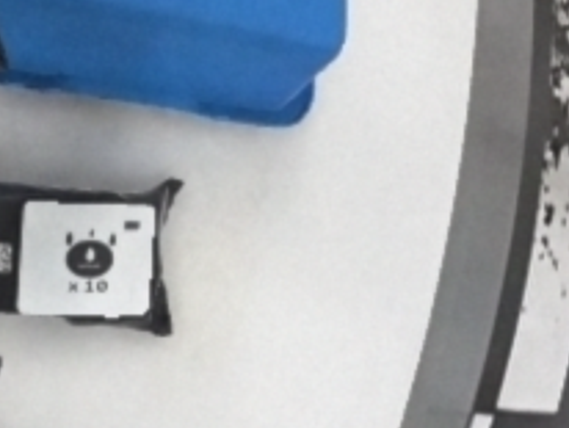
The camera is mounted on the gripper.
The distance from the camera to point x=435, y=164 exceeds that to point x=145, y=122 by twelve centimetres.
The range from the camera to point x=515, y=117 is one hundred sixty-nine centimetres.
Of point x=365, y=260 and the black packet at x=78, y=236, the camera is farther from point x=365, y=260.
